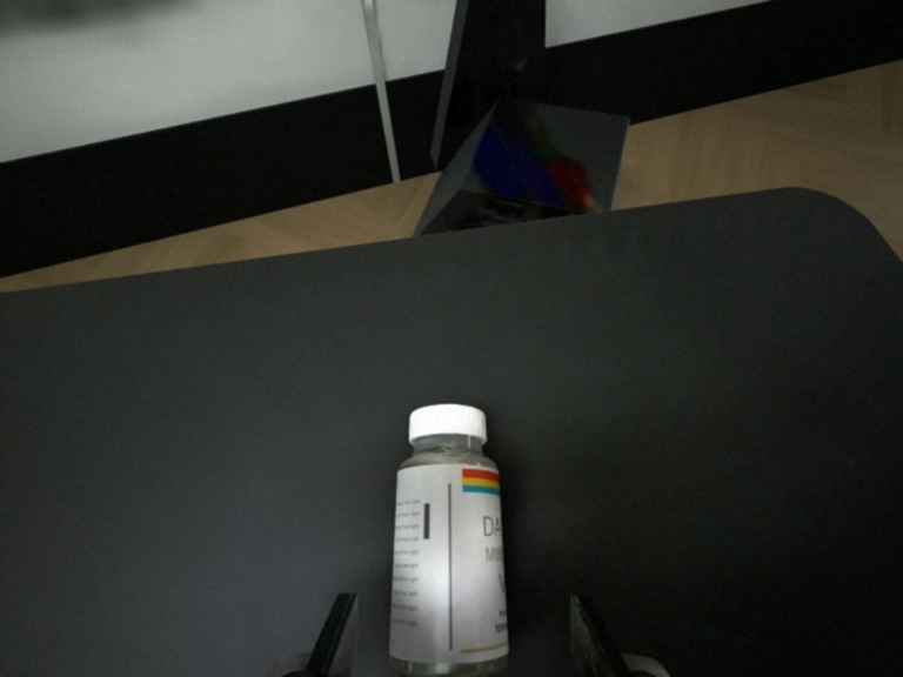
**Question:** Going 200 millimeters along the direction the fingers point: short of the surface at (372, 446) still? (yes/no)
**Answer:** no

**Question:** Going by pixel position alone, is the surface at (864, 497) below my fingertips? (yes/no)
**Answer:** no

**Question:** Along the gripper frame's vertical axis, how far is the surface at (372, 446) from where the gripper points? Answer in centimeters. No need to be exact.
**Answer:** 4 up

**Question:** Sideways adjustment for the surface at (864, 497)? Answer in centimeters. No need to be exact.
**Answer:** 22 right

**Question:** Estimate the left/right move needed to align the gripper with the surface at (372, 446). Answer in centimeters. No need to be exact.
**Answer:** 5 left

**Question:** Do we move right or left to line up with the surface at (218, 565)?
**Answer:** left

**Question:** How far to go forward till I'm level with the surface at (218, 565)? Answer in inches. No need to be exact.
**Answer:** 2

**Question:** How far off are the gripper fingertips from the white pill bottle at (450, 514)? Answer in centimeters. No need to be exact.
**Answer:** 3

